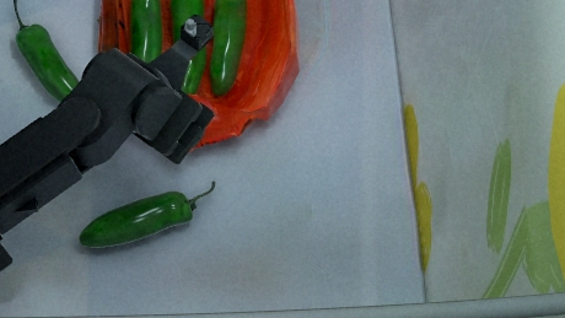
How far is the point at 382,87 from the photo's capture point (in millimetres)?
2434

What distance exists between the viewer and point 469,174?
218.8cm

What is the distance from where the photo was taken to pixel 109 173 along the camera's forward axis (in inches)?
93.10

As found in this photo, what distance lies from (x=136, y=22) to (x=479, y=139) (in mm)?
454

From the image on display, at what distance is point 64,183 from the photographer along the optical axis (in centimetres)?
211.7

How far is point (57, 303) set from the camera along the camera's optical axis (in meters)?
2.301

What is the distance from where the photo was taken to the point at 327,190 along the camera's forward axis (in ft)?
7.806

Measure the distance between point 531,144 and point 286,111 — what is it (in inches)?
18.44

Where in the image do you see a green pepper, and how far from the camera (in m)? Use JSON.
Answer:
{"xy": [230, 16], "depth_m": 2.405}

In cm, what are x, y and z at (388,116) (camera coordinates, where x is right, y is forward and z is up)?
(12.1, 242.1, 4.9)

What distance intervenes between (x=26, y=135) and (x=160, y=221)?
0.896 feet

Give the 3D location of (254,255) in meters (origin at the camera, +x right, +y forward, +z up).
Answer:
(-0.031, 2.342, -0.107)

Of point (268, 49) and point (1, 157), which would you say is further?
point (268, 49)

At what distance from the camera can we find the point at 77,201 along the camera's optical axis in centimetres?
234.9

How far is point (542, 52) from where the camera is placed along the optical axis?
1958 mm

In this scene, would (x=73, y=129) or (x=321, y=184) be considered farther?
(x=321, y=184)

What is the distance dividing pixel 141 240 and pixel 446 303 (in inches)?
41.22

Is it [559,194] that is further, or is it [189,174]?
[189,174]
